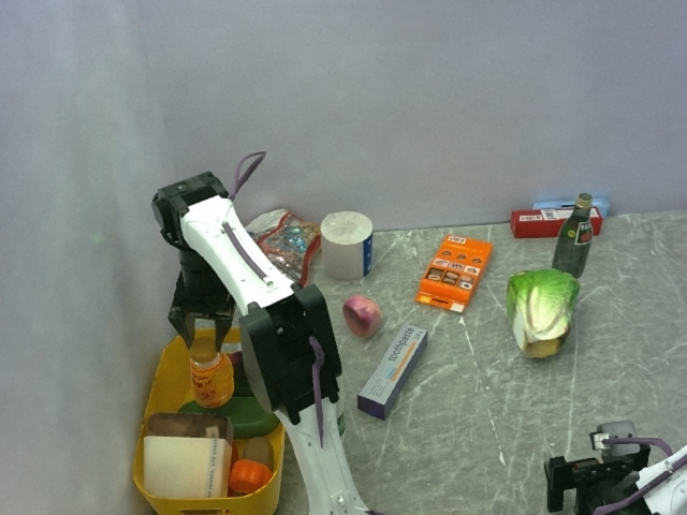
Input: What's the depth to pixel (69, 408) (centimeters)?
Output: Approximately 74 cm.
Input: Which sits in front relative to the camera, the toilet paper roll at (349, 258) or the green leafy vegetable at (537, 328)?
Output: I'd say the green leafy vegetable.
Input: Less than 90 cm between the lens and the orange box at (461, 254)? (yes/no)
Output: No.
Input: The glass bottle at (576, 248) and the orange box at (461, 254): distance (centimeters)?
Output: Estimated: 23 cm.
